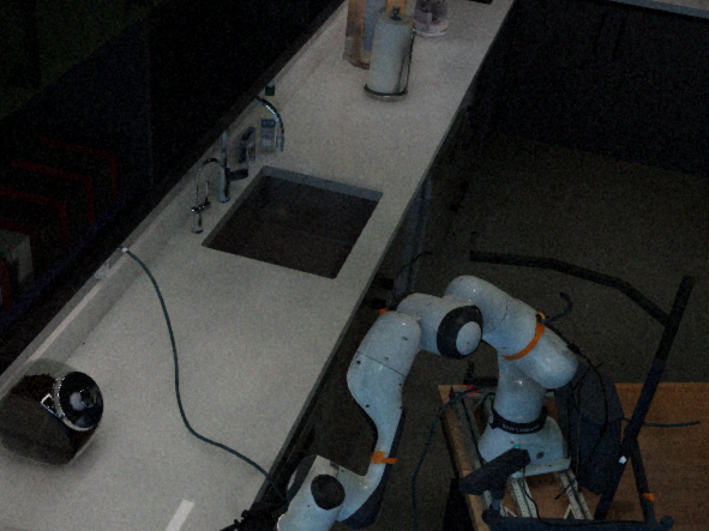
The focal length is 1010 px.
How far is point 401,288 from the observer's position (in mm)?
3628

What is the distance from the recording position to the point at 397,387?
195.3 cm

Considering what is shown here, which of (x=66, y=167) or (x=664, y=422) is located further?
(x=664, y=422)

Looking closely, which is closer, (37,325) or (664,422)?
(37,325)

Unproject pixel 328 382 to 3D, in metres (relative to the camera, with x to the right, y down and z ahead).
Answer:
(-0.067, 0.300, 2.573)

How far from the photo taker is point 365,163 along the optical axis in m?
3.418

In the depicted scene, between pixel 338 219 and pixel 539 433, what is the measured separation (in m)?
1.244

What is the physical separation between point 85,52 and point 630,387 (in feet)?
5.989

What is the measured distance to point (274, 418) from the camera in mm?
2372

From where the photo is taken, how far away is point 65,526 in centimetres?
205.6

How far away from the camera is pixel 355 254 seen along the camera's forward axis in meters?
2.966

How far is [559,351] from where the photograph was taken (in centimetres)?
217.3

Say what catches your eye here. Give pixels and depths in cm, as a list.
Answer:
- jar lid [82, 396]: 211.4 cm
- clear jar [13, 416]: 211.1 cm

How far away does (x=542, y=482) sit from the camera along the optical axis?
2.462 meters

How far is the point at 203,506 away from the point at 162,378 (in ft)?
1.389

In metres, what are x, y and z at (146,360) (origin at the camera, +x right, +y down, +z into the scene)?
(-0.515, 0.235, 2.502)

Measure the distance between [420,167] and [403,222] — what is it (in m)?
0.233

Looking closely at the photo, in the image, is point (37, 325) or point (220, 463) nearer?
point (37, 325)
